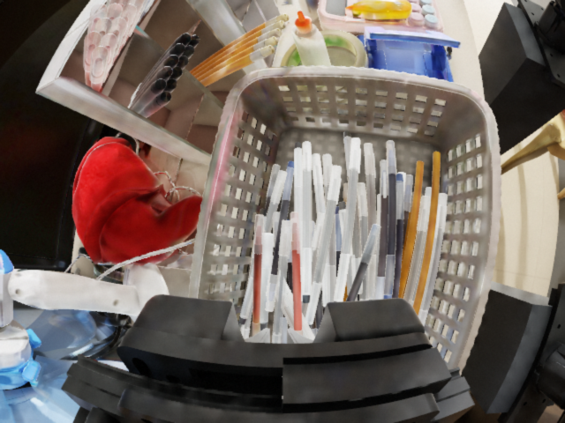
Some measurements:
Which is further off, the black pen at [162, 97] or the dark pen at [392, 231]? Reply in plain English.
Looks like the dark pen.

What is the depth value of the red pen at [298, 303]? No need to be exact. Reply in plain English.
Roughly 19cm.

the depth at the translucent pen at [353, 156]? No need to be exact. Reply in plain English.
Its depth is about 20cm.

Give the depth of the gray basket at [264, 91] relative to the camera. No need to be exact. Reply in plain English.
Roughly 20cm from the viewpoint.

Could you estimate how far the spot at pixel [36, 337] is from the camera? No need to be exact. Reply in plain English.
Around 14cm.

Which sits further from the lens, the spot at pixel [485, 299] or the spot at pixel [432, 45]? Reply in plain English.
The spot at pixel [432, 45] is farther.

